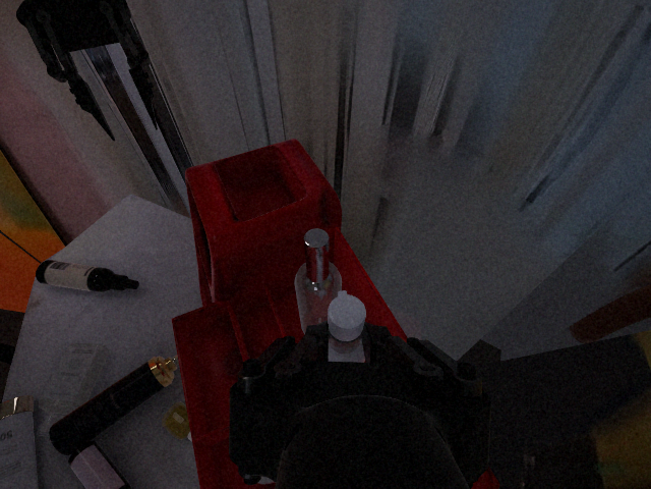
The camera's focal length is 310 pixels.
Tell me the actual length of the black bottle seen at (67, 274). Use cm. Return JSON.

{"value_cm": 11.5}

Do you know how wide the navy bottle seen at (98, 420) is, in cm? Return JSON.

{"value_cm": 4.0}

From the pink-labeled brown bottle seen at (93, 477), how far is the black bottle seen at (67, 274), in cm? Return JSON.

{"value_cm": 29.6}

